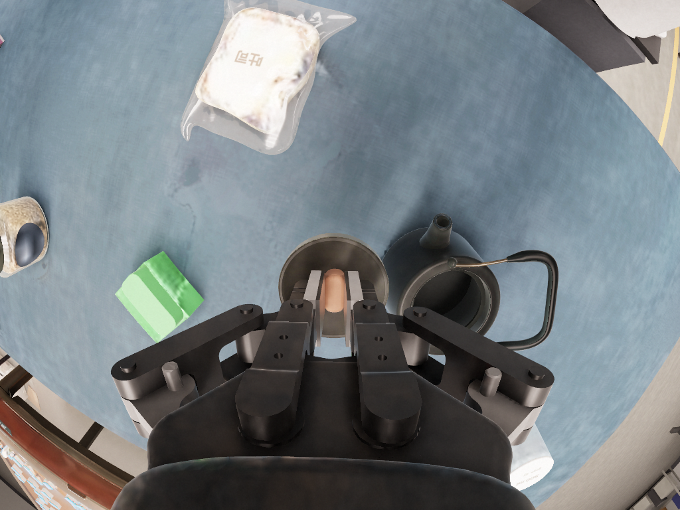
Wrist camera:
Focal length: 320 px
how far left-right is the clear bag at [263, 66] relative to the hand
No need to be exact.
2 in left

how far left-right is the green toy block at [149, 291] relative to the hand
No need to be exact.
6 in left

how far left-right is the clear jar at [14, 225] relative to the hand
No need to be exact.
13 in left

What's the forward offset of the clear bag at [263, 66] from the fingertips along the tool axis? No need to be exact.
around 4 in

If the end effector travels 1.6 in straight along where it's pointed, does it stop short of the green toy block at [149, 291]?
yep

